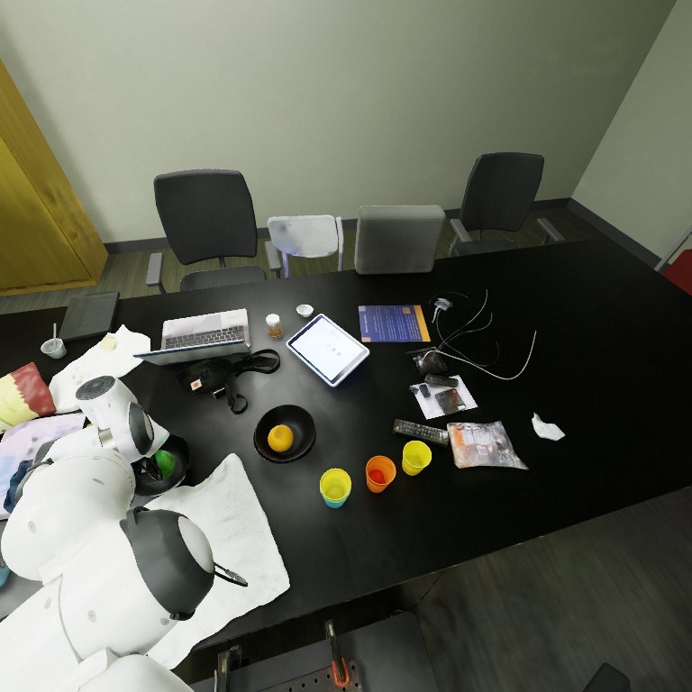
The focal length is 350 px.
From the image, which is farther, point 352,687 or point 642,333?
point 642,333

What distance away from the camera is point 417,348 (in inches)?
52.19

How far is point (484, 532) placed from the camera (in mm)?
904

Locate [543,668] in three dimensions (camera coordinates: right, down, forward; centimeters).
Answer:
(73.1, 119.1, 128.0)

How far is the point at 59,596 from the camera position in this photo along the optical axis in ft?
1.02

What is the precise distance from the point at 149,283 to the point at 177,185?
50.0 cm

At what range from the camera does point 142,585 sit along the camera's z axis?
0.32 metres

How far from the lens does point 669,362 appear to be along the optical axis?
1334 millimetres

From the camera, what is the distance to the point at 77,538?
344 millimetres

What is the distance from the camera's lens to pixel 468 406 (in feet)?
3.80

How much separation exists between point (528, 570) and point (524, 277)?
1.30 m

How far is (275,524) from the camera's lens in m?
0.90

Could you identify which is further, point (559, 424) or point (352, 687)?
point (559, 424)

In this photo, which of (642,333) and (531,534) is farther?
(642,333)

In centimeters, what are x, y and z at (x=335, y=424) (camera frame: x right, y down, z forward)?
(-3.3, 24.9, 109.4)

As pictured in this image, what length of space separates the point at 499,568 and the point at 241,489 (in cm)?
122.3

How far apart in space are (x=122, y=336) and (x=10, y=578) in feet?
2.47
